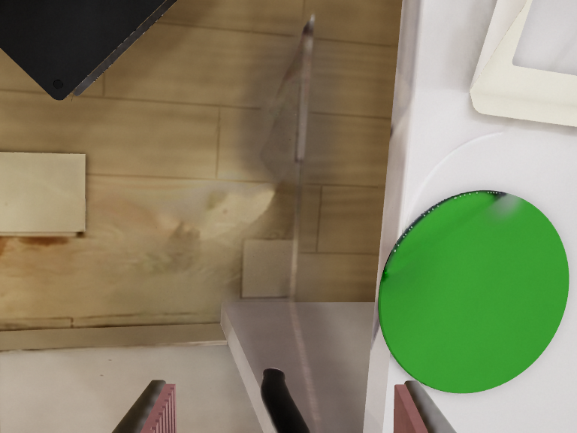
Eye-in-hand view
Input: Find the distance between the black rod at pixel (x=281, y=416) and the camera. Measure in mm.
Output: about 613 millimeters
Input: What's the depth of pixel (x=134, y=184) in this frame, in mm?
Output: about 1250 millimeters
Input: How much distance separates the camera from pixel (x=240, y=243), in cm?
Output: about 131.9 centimeters
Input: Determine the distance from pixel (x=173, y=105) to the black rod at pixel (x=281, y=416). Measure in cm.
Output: about 78.0 centimeters
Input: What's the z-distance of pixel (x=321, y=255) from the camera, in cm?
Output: about 136.5 centimeters
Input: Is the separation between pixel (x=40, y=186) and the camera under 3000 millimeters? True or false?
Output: true
